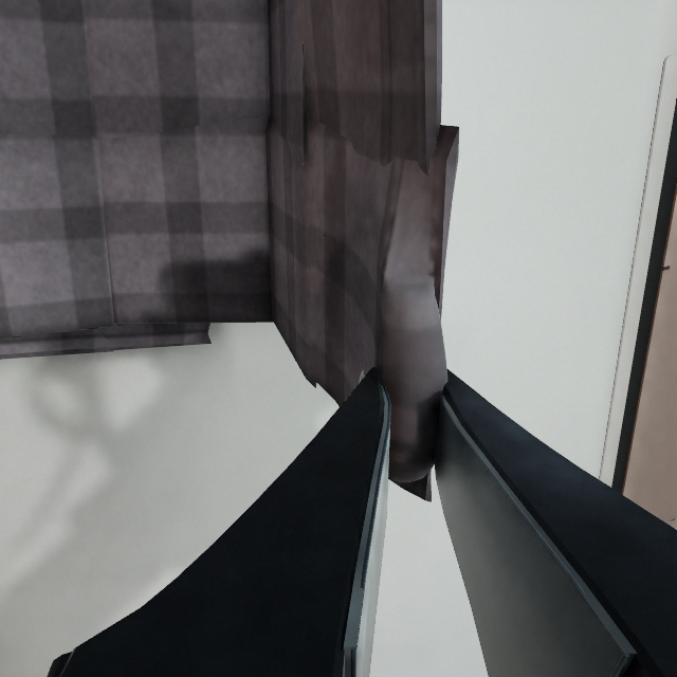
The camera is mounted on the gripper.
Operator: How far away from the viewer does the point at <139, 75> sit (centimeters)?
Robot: 23.7 centimetres
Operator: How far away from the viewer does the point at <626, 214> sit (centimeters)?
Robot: 39.7 centimetres
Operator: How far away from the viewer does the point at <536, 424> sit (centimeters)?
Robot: 43.7 centimetres
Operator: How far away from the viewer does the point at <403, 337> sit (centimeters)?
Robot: 11.7 centimetres
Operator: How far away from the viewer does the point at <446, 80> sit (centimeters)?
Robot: 31.2 centimetres
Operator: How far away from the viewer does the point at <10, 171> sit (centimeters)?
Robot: 23.7 centimetres
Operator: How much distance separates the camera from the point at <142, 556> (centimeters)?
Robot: 34.3 centimetres
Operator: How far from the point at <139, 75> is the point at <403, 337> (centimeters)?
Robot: 17.9 centimetres
